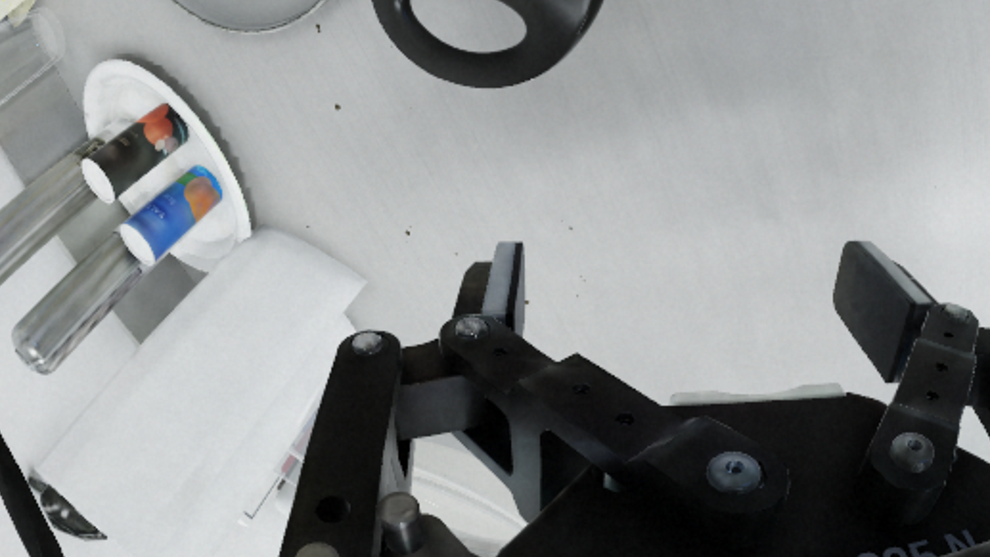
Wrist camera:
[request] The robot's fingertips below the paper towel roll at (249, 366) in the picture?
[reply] No.
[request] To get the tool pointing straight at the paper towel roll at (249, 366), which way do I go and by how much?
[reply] 25.0 centimeters left, then 17.9 centimeters down.
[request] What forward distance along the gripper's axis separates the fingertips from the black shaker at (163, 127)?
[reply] About 26.3 centimeters.
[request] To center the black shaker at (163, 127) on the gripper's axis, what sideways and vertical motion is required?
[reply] 34.8 centimeters left, then 2.8 centimeters down.
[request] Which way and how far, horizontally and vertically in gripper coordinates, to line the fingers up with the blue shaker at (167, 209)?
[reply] 34.4 centimeters left, then 9.0 centimeters down.
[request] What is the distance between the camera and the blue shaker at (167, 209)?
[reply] About 43.2 centimeters.
